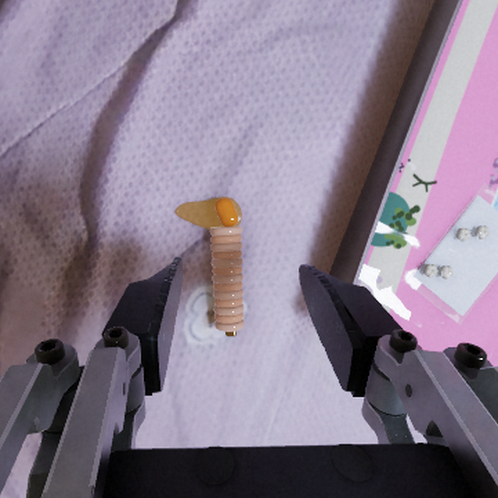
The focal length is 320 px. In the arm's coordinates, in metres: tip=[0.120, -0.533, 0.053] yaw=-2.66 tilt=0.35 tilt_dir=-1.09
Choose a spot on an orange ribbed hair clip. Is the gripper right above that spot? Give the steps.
Orange ribbed hair clip: pixel (219, 223)
Spot straight below the gripper: (235, 261)
Gap right in the picture ≈ -0.009 m
Gap up in the picture ≈ 0.022 m
Picture right, in the arm's axes = (cos(yaw), sin(yaw)) = (cos(-2.66), sin(-2.66)) = (-0.886, -0.463)
Picture up, in the arm's axes = (-sin(yaw), cos(yaw)) = (0.463, -0.886)
Move = gap right · picture right + gap up · picture up = -0.009 · (-0.886, -0.463) + 0.022 · (0.463, -0.886) = (0.018, -0.015) m
Target = tip + move = (0.120, -0.533) + (0.018, -0.015) = (0.138, -0.548) m
Length of the move = √(0.018² + (-0.015)²) = 0.023 m
Lined up (within 0.02 m)? 0.023 ≥ 0.02, so no
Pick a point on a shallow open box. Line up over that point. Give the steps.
Shallow open box: pixel (432, 40)
Spot straight below the gripper: (235, 261)
Gap right in the picture ≈ 0.105 m
Gap up in the picture ≈ 0.122 m
Picture right, in the arm's axes = (cos(yaw), sin(yaw)) = (cos(-2.66), sin(-2.66)) = (-0.886, -0.463)
Picture up, in the arm's axes = (-sin(yaw), cos(yaw)) = (0.463, -0.886)
Move = gap right · picture right + gap up · picture up = 0.105 · (-0.886, -0.463) + 0.122 · (0.463, -0.886) = (-0.037, -0.157) m
Target = tip + move = (0.120, -0.533) + (-0.037, -0.157) = (0.083, -0.690) m
Length of the move = √((-0.037)² + (-0.157)²) = 0.161 m
Lined up already (within 0.02 m)? 0.161 ≥ 0.02, so no
